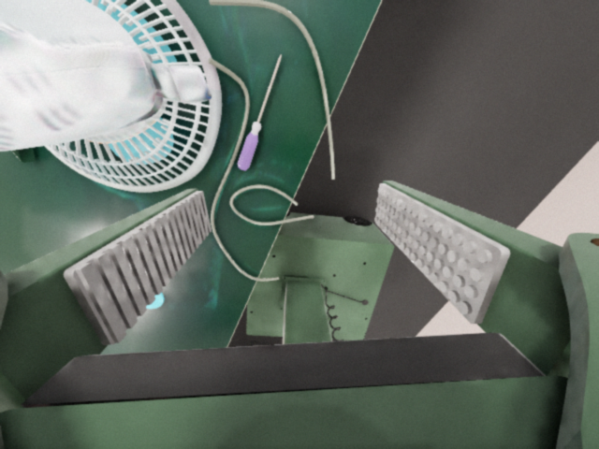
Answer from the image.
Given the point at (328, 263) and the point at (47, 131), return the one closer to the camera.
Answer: The point at (47, 131).
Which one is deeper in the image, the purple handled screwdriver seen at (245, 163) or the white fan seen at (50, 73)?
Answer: The purple handled screwdriver.
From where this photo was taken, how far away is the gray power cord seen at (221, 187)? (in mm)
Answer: 297 mm.
